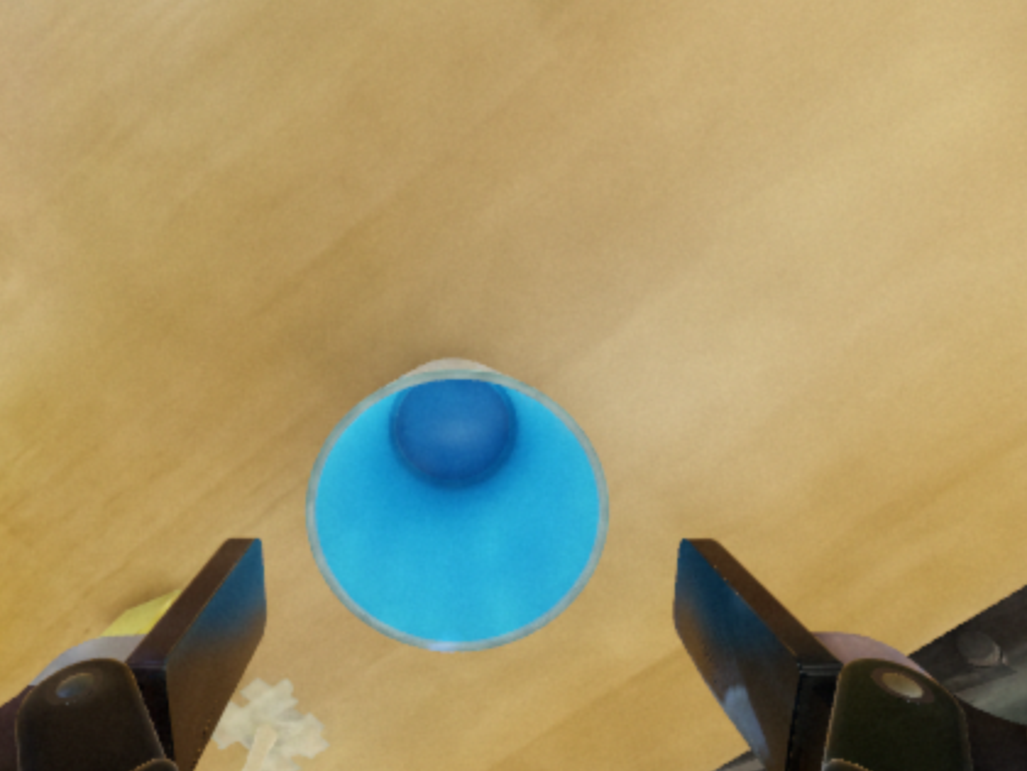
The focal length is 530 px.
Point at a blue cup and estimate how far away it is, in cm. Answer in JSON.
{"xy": [456, 458], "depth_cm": 21.7}
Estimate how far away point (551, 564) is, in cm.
15.3
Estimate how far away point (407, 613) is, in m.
0.149
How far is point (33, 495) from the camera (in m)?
0.223
